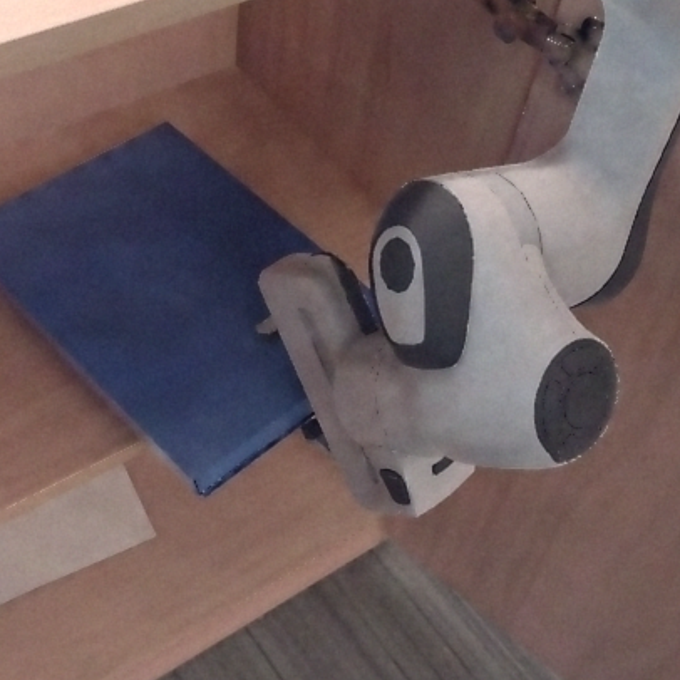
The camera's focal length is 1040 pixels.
<question>how far between the spot at (x=149, y=588) and the blue folder @ (x=124, y=312)
I need it in centimeters. Format: JSON</question>
<answer>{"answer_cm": 44.6}</answer>
<question>how far between the spot at (x=280, y=124) and the spot at (x=367, y=64)
I need it in centimeters. Format: JSON</question>
<answer>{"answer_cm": 16.1}</answer>
<question>how far between the spot at (x=277, y=347) and the spot at (x=188, y=501)
I need it in centimeters. Format: JSON</question>
<answer>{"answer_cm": 46.5}</answer>
<question>how far between the spot at (x=216, y=370) and the spot at (x=592, y=123)
I need it in centimeters. Format: JSON</question>
<answer>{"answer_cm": 33.5}</answer>
<question>Could you estimate how far the blue folder @ (x=124, y=312) is from the camera in centimeters? Format: JSON</question>
<answer>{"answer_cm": 82.8}</answer>
<question>Estimate the camera's range to the spot at (x=277, y=347). I need it in centimeters. Format: JSON</question>
<answer>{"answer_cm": 82.6}</answer>
